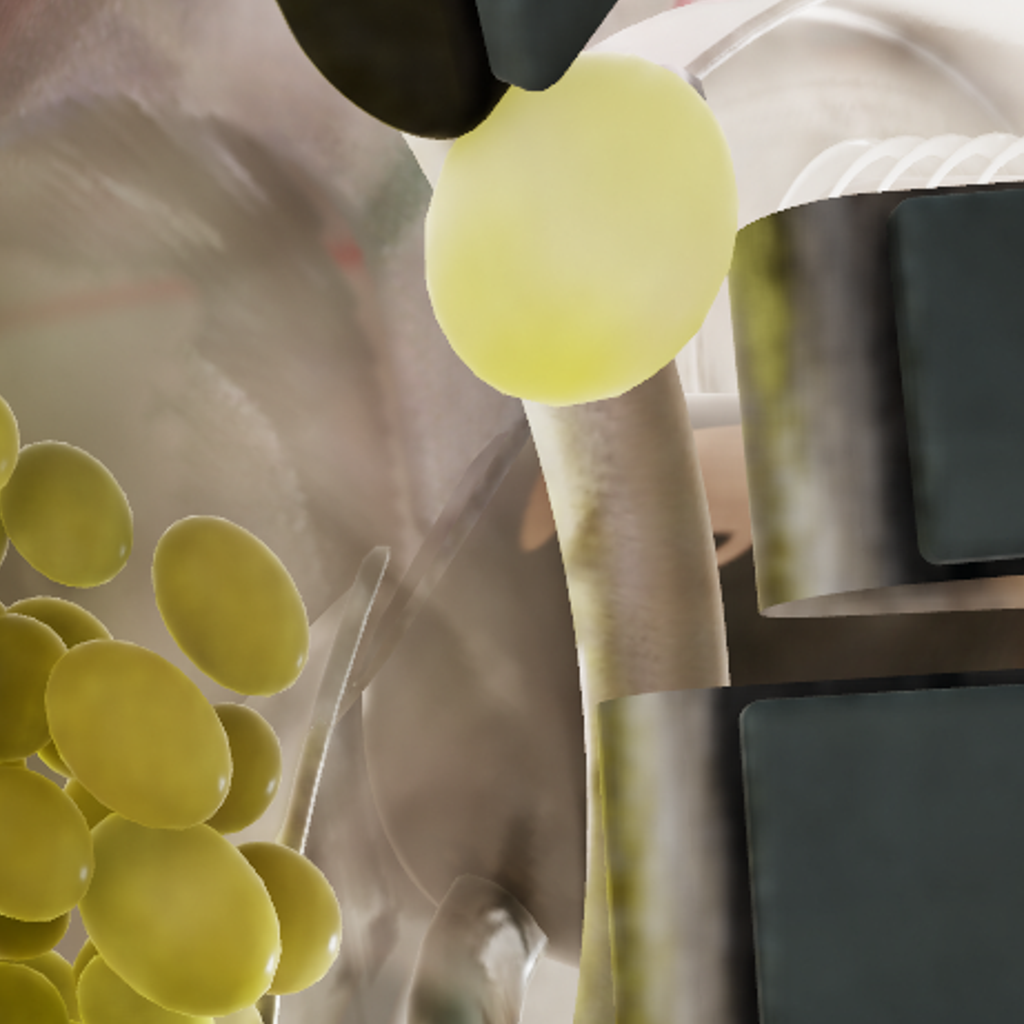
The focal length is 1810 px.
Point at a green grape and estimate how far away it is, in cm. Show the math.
Pixel: (605, 214)
Endpoints: (458, 355), (708, 105)
Size in the image = sqrt((708 - 458)**2 + (355 - 105)**2) = 354 px
Actual size ~ 2.2 cm
Distance = focal length * actual size / size in the image = 1810 * 2.2 / 354 = 11.2 cm
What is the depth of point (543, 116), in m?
0.106
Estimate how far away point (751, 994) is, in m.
0.107
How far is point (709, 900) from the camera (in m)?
0.108
